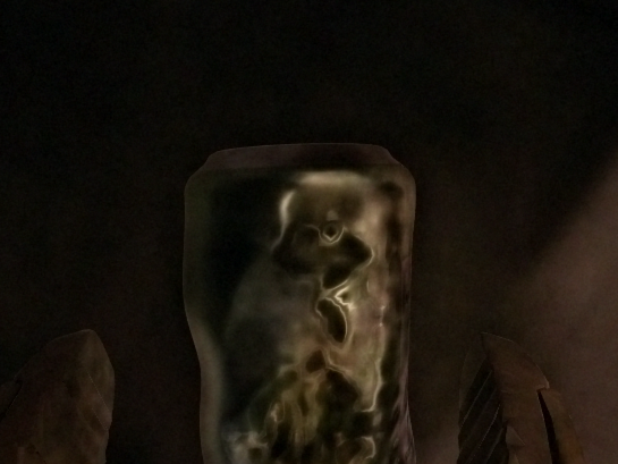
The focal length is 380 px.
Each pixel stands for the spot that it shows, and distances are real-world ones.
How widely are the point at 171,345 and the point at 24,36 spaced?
0.479ft

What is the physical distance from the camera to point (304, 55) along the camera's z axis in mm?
142

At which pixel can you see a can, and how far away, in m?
[297,304], 0.089 m

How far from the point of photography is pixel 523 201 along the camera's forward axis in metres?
0.132

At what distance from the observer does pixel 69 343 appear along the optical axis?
98mm

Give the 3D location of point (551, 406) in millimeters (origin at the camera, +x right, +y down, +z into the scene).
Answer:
(53, 38, 80)

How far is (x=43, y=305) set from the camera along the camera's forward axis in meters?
0.186

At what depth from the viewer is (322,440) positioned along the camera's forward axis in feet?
0.318

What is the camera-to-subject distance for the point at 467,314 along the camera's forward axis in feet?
0.461

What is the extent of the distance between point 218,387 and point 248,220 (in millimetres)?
46

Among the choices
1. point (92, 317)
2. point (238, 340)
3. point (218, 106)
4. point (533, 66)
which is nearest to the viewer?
point (238, 340)

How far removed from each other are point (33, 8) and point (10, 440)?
6.75 inches

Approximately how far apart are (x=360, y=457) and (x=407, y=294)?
0.144 feet

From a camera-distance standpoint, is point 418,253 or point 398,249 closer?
point 398,249

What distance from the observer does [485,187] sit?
0.134m

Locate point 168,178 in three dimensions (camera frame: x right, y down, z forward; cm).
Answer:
(-5.8, -2.2, 16.2)

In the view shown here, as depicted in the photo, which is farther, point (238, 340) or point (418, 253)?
point (418, 253)

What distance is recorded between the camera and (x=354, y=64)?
13.9cm
